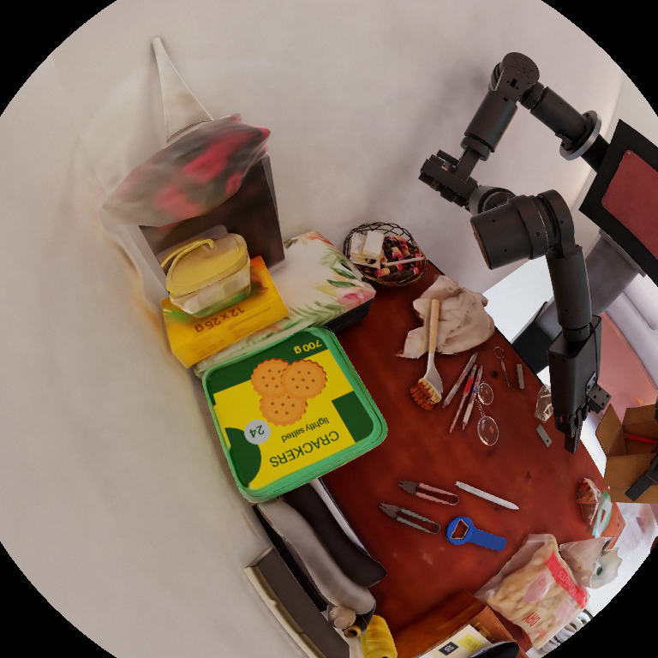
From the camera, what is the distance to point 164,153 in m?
0.206

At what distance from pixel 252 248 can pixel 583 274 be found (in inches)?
17.21

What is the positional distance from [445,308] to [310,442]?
34.8 cm

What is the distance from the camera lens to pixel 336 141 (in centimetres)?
41.5

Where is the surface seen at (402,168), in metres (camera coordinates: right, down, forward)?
(0.171, -0.376, 0.538)

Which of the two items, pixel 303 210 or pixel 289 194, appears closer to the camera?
pixel 289 194

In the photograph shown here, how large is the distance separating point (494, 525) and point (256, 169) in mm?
648

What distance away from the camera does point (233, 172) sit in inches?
9.78

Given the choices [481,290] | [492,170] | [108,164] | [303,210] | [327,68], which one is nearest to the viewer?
[108,164]

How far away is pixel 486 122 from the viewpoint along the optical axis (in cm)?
34.6

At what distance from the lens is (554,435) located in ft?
1.215

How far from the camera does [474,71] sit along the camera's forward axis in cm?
36.4

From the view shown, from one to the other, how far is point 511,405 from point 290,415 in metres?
0.404

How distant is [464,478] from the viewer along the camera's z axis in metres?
0.356

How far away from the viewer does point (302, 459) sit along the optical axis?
294 mm

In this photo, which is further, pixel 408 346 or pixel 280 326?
pixel 408 346

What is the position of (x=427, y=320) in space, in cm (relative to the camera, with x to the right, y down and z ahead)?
(18.8, -1.5, 49.0)
